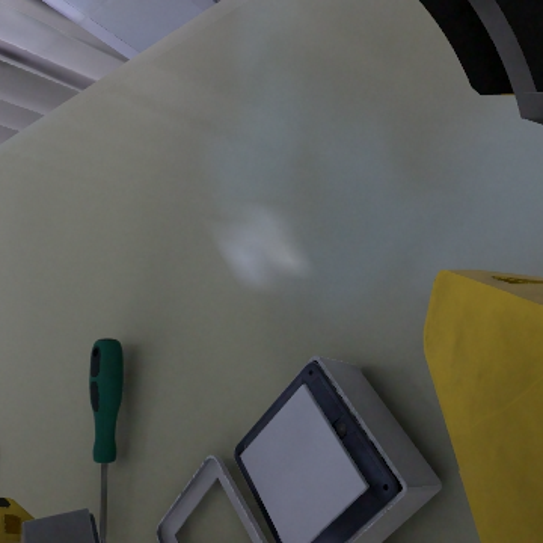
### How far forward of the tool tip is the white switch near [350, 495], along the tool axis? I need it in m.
Approximately 0.134 m

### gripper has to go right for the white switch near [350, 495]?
Yes

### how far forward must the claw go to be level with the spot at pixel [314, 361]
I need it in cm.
Approximately 20.3 cm

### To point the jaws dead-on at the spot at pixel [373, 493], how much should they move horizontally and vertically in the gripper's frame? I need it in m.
Right 0.096 m; down 0.194 m

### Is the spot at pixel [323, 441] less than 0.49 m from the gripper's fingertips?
Yes

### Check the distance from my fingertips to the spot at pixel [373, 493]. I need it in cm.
Approximately 25.4 cm

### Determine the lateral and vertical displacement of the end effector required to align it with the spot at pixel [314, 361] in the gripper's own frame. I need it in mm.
Right 76 mm; down 169 mm

